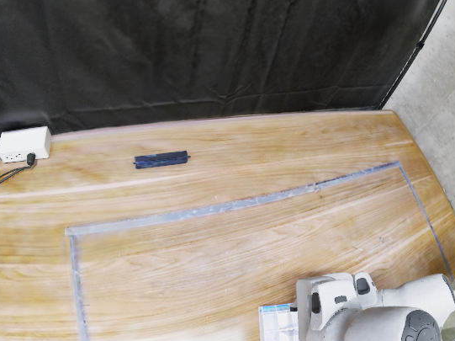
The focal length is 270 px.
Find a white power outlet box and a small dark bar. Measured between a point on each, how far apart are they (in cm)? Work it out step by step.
White power outlet box: pixel (13, 142), depth ≈ 54.2 cm
Small dark bar: pixel (147, 162), depth ≈ 62.1 cm
Gap in the image plane ≈ 34.3 cm
Depth gap = 62.1 - 54.2 = 7.9 cm
Straight-line distance = √(gap in the image plane² + depth gap²) = √(34.3² + 7.9²) = 35.2 cm
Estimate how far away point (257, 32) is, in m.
0.55
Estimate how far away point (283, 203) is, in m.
0.64
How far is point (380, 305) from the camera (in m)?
0.34
